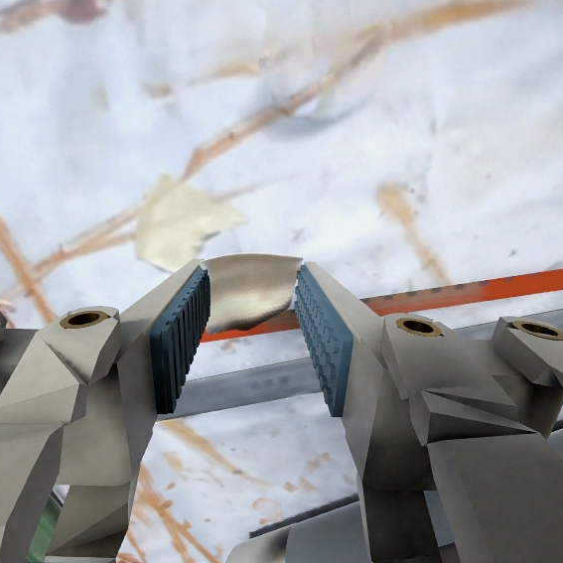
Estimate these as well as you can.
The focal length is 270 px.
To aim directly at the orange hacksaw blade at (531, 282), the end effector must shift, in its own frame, down.
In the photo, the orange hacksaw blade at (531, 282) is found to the right of the gripper.
